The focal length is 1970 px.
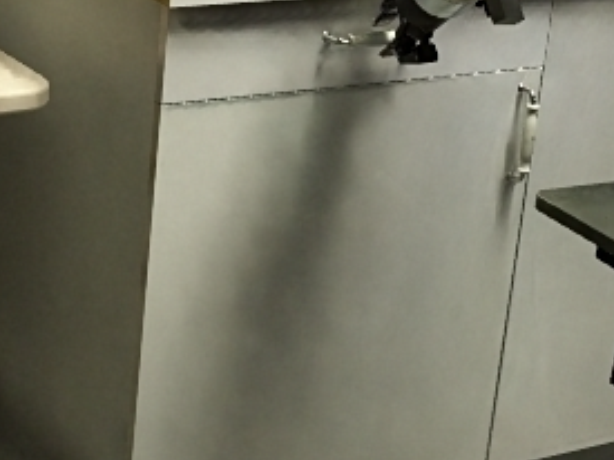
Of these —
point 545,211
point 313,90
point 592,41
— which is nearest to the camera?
point 545,211

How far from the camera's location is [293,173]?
2.538 metres

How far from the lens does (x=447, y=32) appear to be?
2.594 m

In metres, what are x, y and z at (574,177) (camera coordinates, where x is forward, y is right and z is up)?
(2.824, 0.382, 0.075)

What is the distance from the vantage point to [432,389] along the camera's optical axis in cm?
281.9

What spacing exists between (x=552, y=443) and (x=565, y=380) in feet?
0.337

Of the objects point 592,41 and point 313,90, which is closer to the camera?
point 313,90

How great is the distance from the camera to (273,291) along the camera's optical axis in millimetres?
2591

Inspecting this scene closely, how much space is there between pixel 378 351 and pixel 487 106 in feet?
1.217

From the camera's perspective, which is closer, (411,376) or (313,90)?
(313,90)

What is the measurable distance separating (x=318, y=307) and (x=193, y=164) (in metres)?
0.314

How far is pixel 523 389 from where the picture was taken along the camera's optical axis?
2.920 metres

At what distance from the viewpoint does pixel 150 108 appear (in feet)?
7.903

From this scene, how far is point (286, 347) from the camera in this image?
2.638m

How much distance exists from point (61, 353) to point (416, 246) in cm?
50.9

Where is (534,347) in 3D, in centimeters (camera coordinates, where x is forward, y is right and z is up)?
(290.2, 33.2, -17.1)

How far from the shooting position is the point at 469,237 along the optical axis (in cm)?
275.3

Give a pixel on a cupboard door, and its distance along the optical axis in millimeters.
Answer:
(266, 313), 2598 millimeters
